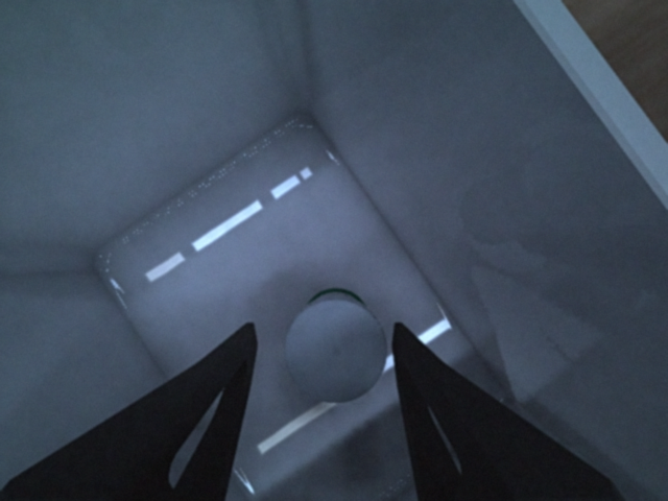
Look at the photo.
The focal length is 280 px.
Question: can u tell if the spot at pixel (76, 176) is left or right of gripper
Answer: left

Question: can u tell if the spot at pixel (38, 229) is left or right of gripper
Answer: left

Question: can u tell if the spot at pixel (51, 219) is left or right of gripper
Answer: left

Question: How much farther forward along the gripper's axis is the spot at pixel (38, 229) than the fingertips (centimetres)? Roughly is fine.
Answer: 2 centimetres

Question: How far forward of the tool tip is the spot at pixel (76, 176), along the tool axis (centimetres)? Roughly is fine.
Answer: 2 centimetres

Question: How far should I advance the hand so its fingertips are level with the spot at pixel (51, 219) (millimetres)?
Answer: 25 millimetres

